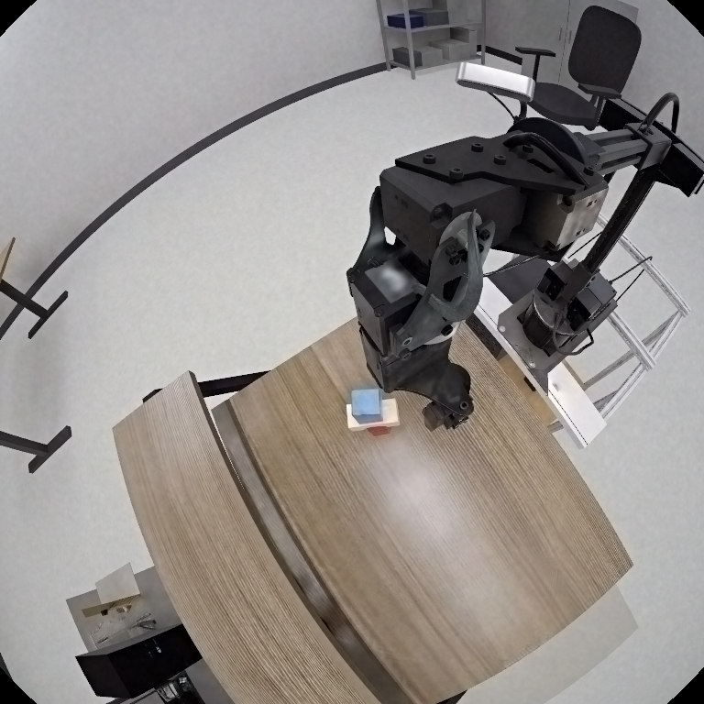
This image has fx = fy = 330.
Question: The spot at [382, 269] is how far from the camera?
Answer: approximately 0.137 meters

Question: Work out whether the blue cube at [368, 402] or the spot at [419, 167] is the more distant one.
Answer: the blue cube at [368, 402]

Question: What's the straight distance from the spot at [676, 179] over to the spot at [225, 654]?
Answer: approximately 0.666 meters

Question: Is it the case that the spot at [676, 179] is closer to the camera than the spot at [310, 513]?
Answer: yes

Question: Tell me if the spot at [181, 561] is nearer to the camera than 0.15 meters.
Answer: no

Question: Which object has the greater depth, the spot at [615, 148] or the spot at [225, 654]?
Answer: the spot at [225, 654]

